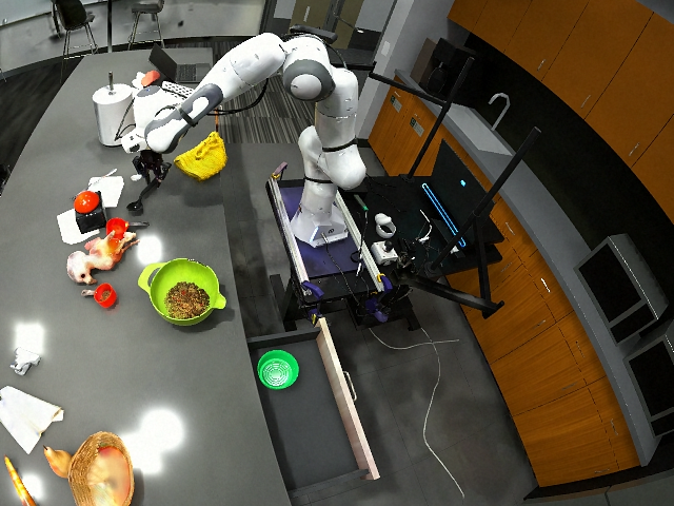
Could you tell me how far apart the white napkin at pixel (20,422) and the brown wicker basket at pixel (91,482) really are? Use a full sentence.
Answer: Between the white napkin at pixel (20,422) and the brown wicker basket at pixel (91,482), the distance is 25.3 centimetres.
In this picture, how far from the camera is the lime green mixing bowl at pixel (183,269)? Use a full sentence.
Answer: The camera is separated from the lime green mixing bowl at pixel (183,269) by 86.6 centimetres.
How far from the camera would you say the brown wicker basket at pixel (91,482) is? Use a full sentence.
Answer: From where the picture was taken, the brown wicker basket at pixel (91,482) is about 49.0 centimetres away.
